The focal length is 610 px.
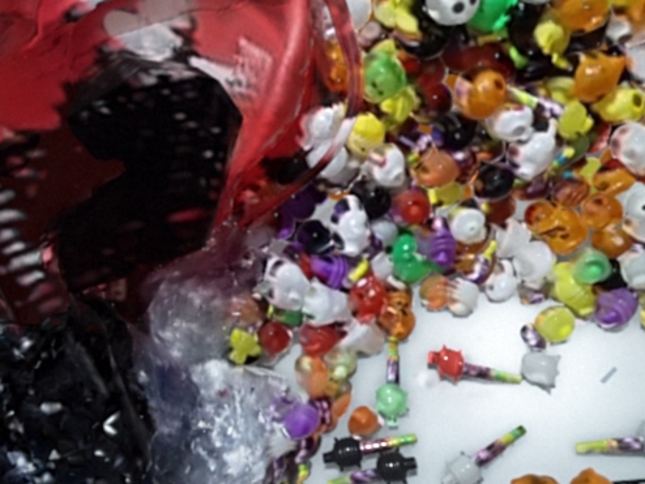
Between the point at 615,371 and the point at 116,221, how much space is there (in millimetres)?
439

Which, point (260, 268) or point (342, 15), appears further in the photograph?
point (260, 268)

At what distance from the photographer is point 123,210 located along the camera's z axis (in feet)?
1.642

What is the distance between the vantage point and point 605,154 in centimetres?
55.0

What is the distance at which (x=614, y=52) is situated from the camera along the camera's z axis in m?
0.515

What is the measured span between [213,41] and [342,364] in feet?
1.067

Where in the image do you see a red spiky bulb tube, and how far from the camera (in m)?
(447, 362), 0.530 m

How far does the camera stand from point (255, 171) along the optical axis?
0.562 m

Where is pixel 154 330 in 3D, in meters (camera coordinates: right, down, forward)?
(-0.156, 0.084, 0.566)

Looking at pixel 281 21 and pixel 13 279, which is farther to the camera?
pixel 281 21

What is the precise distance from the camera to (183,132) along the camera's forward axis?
0.515 metres

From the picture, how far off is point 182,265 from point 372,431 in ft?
0.749

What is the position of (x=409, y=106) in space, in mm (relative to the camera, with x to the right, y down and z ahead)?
(77, -117, 552)

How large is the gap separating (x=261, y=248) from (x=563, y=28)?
0.315 meters

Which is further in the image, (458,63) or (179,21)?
(179,21)

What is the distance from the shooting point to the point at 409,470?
0.512 metres

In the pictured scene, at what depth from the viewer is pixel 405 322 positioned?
1.830ft

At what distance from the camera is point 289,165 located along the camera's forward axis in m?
0.550
